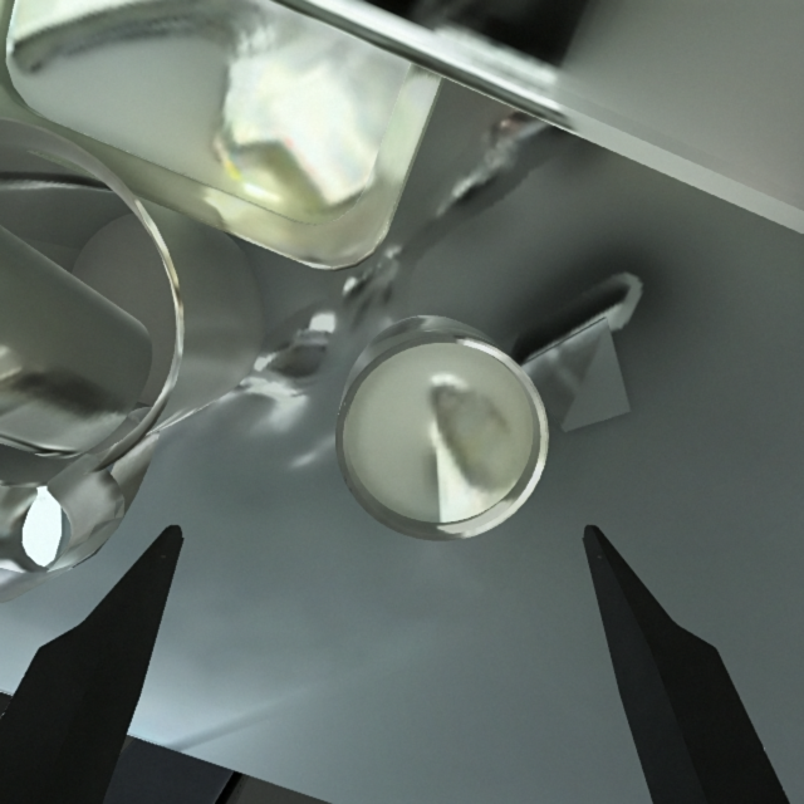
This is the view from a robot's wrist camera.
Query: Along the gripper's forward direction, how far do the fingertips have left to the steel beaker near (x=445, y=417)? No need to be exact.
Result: 7 centimetres
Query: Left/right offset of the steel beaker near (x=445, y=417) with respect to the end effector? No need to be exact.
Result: 2 centimetres right
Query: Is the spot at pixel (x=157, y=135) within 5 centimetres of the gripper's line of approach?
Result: no
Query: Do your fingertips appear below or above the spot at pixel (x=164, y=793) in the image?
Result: above
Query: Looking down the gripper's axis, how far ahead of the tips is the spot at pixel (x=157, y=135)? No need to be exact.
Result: 13 centimetres
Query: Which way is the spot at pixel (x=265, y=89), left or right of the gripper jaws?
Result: left
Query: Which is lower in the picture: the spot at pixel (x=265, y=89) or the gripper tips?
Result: the gripper tips
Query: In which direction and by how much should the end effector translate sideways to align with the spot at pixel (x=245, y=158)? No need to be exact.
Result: 6 centimetres left
